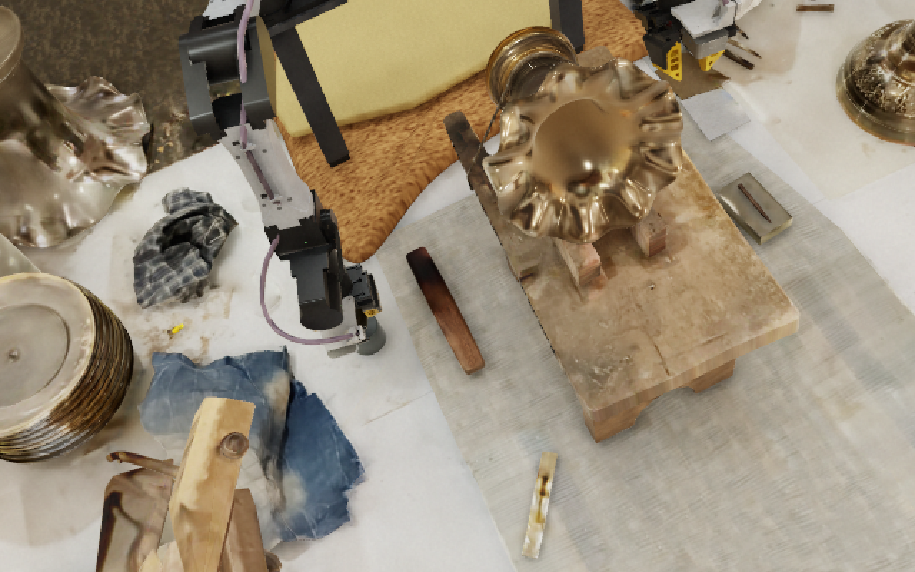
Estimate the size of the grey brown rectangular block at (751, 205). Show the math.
Actual size ~ 11.2 cm
Edges: (730, 183), (777, 234)
Size in the image = sqrt((777 - 730)**2 + (234 - 183)**2) = 69 px
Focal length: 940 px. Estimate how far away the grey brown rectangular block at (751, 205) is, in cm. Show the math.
Distance = focal length * actual size / size in the image = 940 * 11.2 / 69 = 152.6 cm
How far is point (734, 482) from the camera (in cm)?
129.5
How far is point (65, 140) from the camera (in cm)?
172.2
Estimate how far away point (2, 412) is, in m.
1.38
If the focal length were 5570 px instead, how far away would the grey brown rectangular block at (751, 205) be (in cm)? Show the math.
Distance = focal length * actual size / size in the image = 5570 * 11.2 / 69 = 904.1 cm
